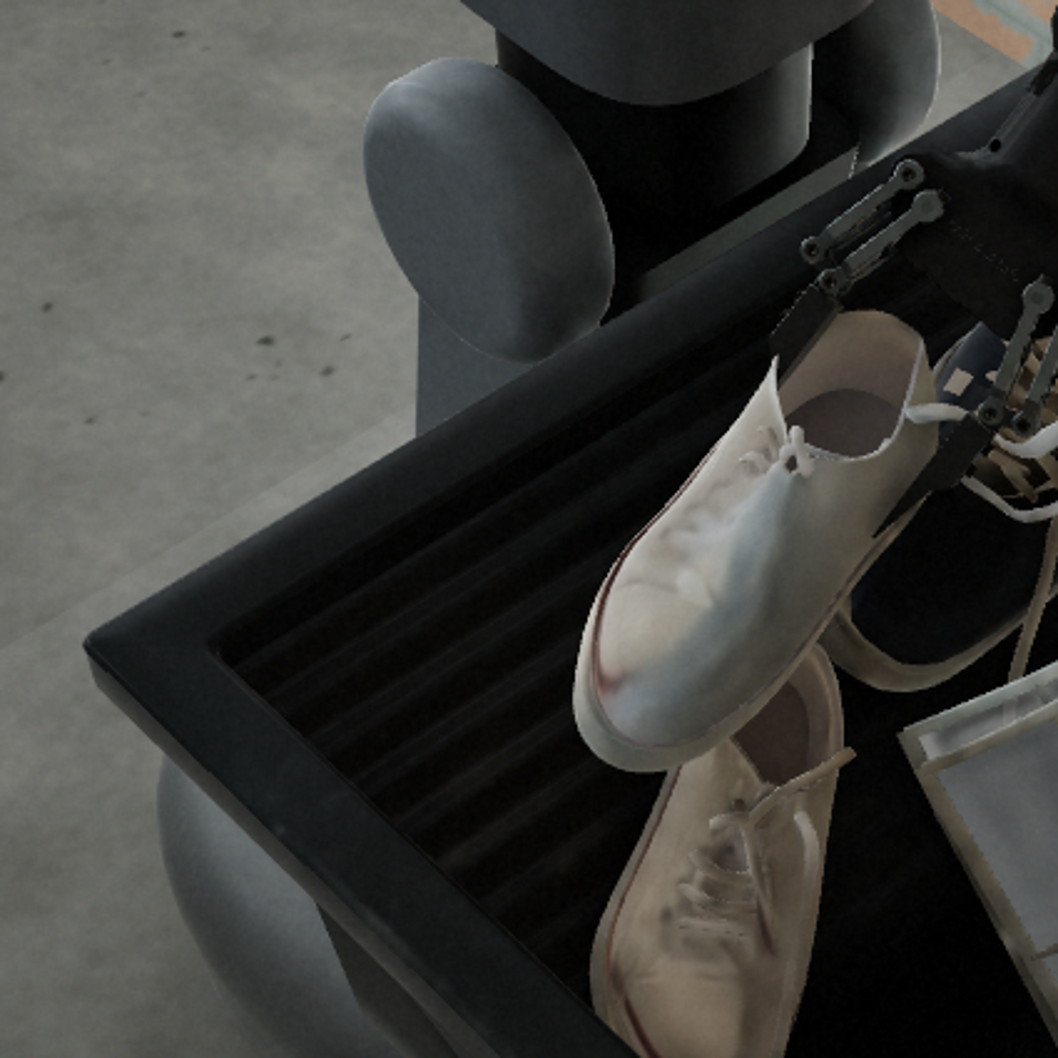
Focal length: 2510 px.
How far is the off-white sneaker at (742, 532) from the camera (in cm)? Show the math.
Actual size ≈ 7.6 cm
Edge pixels: (682, 485), (838, 607)
Apparent size = sqrt((838 - 682)^2 + (607 - 485)^2) = 198 px
Depth = focal length * actual size / apparent size = 2510 * 7.6 / 198 = 96.3 cm
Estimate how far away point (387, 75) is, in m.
2.550
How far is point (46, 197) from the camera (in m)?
2.427
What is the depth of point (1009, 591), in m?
1.074
